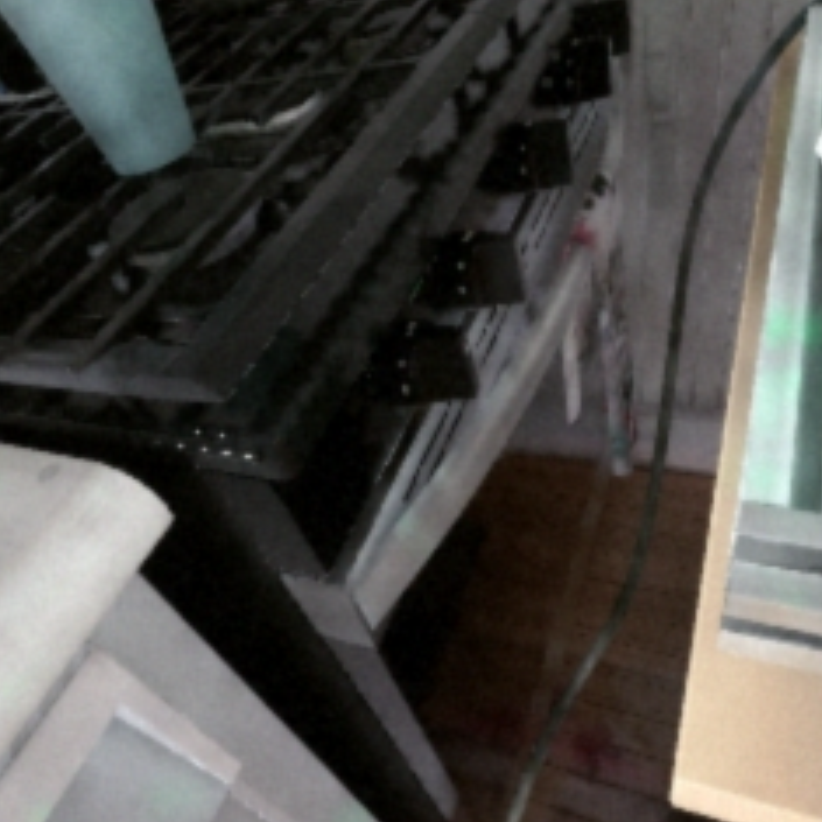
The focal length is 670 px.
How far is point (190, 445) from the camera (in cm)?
29.4
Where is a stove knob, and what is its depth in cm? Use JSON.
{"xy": [487, 267], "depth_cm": 43.2}
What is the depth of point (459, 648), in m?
0.579
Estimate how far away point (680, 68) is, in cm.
83.2
